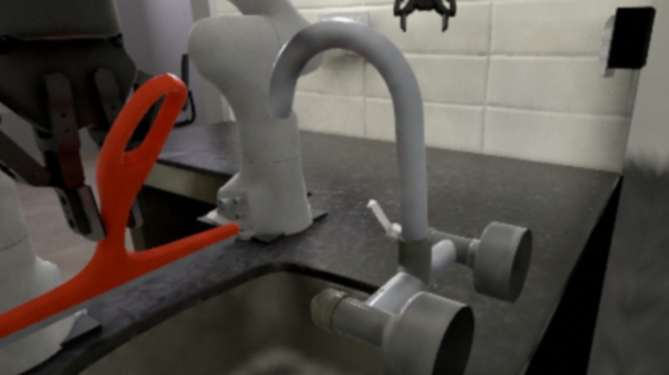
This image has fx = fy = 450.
Prompt: Depth order question: does the tap handle at column 374, row 211 come after the wall socket at column 607, row 46 going away from the camera?
Response: nope

Prompt: Depth order question: does pixel column 405, row 119 come after the grey wall tap at column 412, row 316 going away from the camera?
Response: yep

Prompt: Depth order question: does pixel column 70, row 70 come after pixel column 621, row 131 going away from the camera?
Response: nope

Prompt: Depth order question: does the orange squeegee at column 129, row 173 come after pixel column 9, row 196 going away from the camera?
Response: nope

Prompt: Depth order question: does pixel column 549, row 37 come after pixel column 53, row 182 going away from the camera?
Response: yep

Prompt: the depth at pixel column 307, row 321?
Response: 0.786 metres

